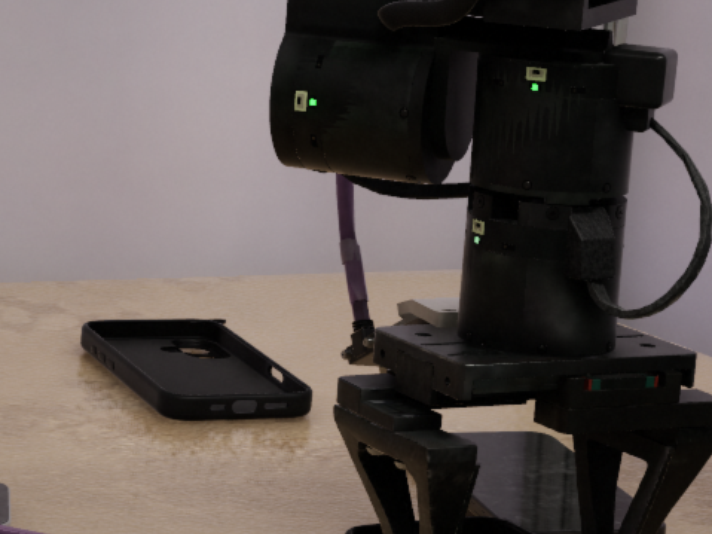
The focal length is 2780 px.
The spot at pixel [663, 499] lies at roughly 102 centimeters from the camera.
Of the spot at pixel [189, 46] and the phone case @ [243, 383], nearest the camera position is the phone case @ [243, 383].
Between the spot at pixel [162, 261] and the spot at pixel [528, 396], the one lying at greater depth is the spot at pixel [162, 261].
